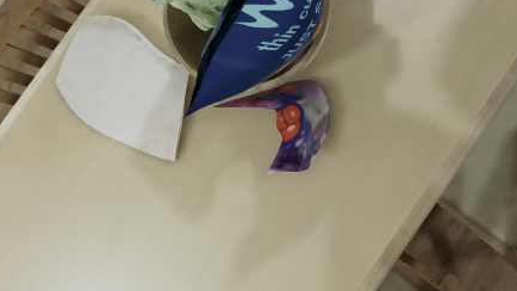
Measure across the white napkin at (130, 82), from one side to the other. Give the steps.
True size ≈ 19.3 cm
Opposite edges: (107, 135), (149, 41)
Size in the image = √((149 - 107)² + (135 - 41)²) = 103 px
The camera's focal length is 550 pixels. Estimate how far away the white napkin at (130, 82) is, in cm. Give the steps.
Distance = focal length × true size / size in the image = 550 × 19.3 / 103 = 103.1 cm
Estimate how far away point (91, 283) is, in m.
0.99
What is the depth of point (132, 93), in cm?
100.9
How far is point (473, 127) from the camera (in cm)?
93.2
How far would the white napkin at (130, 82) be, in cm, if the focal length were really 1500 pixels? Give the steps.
Distance = focal length × true size / size in the image = 1500 × 19.3 / 103 = 281.1 cm
